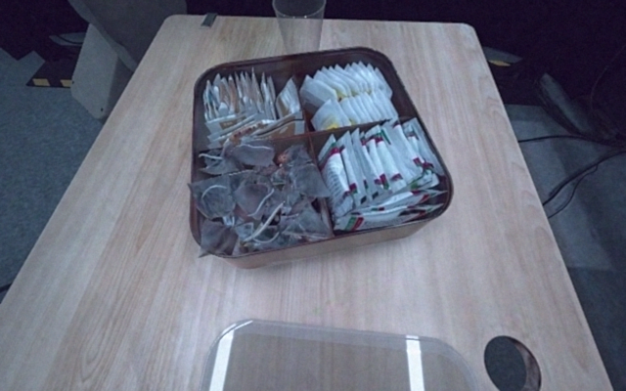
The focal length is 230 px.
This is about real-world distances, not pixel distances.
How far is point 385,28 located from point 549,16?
1420 mm

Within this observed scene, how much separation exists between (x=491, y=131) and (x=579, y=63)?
58.07 inches

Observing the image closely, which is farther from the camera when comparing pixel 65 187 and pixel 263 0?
pixel 263 0

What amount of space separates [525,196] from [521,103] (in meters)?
1.287

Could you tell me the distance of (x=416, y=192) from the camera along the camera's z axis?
209 mm

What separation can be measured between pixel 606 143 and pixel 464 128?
134.6cm

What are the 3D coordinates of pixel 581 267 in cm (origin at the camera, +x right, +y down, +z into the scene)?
(98.8, 26.4, 84.0)

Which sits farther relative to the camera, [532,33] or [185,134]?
[532,33]

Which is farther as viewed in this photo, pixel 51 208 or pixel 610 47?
pixel 610 47

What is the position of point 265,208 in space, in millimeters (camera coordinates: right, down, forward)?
(-45, 12, 215)

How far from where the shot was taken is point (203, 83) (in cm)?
29.5

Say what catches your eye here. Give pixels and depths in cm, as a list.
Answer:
- mesh tea bags (247, 194): 21.7 cm
- mesh tea bag (262, 149): 24.0 cm

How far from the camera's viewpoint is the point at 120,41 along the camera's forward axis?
0.481 meters

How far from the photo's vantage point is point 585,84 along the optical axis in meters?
1.126

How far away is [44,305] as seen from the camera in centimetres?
23.7

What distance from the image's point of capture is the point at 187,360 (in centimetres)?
21.7

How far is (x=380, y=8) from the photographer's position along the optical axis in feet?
4.150

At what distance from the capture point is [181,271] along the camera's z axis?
0.251m
